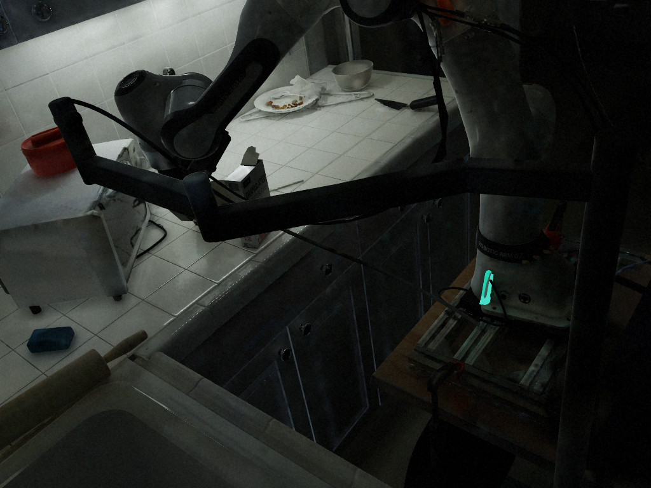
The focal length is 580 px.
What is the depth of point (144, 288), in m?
1.180
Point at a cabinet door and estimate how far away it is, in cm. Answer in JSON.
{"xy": [333, 370], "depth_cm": 155.4}
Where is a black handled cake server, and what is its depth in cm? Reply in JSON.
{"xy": [431, 101], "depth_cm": 165.6}
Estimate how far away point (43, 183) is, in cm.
118.4
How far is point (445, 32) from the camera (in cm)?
87.5
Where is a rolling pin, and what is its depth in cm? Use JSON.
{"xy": [94, 365], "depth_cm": 94.8}
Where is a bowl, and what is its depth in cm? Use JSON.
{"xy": [353, 70], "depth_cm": 197.7}
